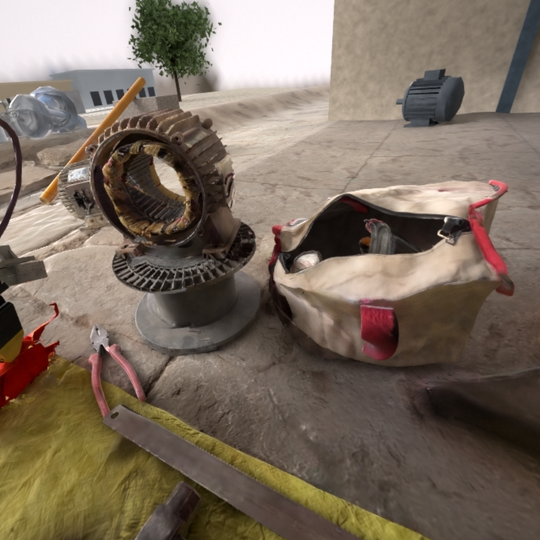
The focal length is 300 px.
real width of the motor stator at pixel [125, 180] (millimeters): 206
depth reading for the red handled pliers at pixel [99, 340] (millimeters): 514
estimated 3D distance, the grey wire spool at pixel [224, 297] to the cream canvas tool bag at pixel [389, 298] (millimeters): 285
